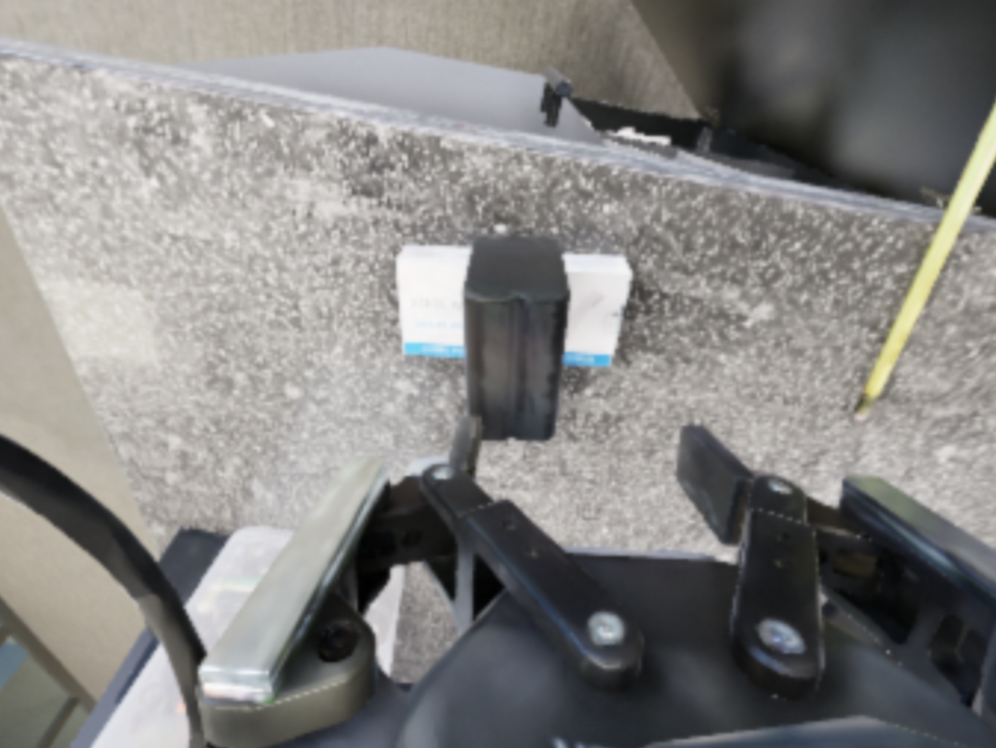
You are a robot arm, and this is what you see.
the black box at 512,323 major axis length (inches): 3
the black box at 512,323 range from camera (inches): 6
